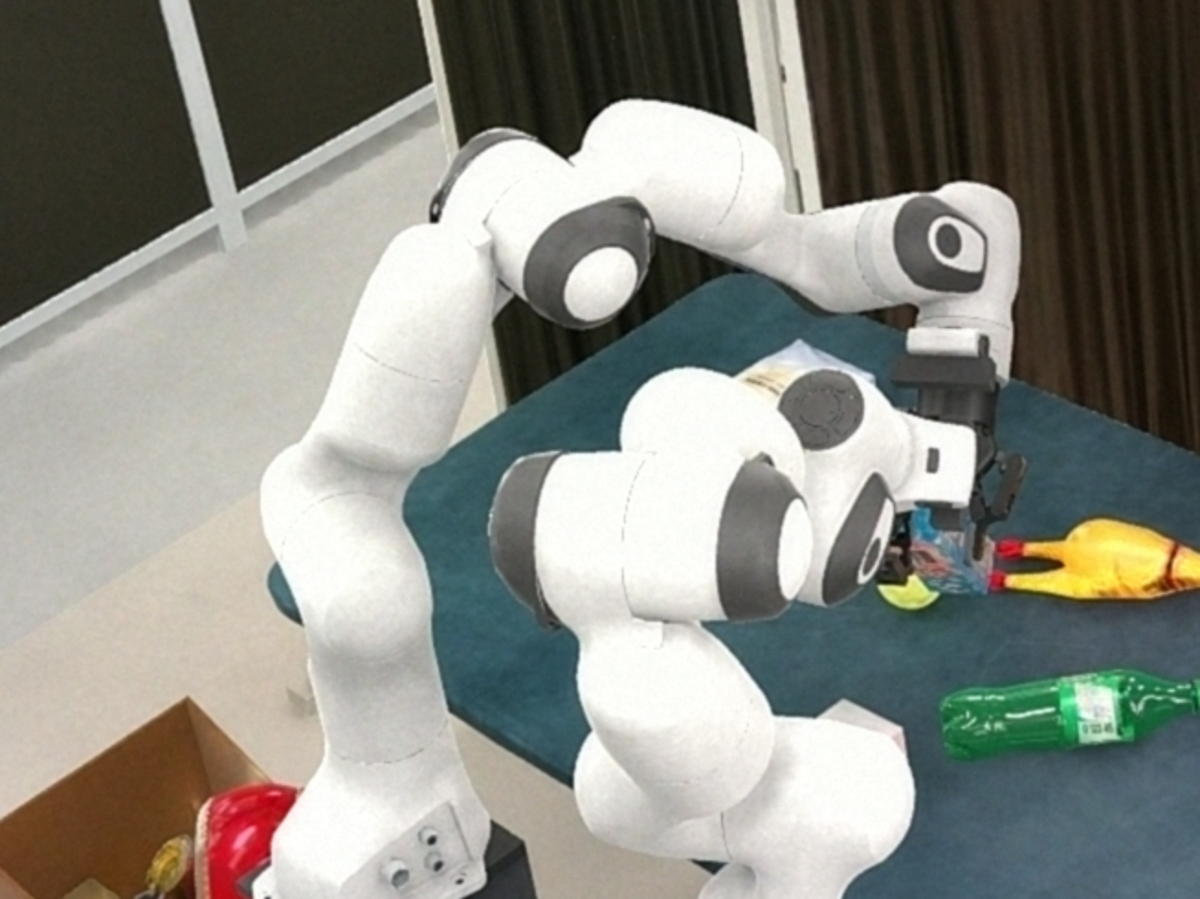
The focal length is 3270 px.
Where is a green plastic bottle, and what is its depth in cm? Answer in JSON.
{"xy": [1050, 705], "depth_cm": 290.5}
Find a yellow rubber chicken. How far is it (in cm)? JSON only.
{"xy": [1100, 560], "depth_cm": 307.9}
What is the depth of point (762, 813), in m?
2.38
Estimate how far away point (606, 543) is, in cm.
214.5
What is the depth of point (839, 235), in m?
2.94
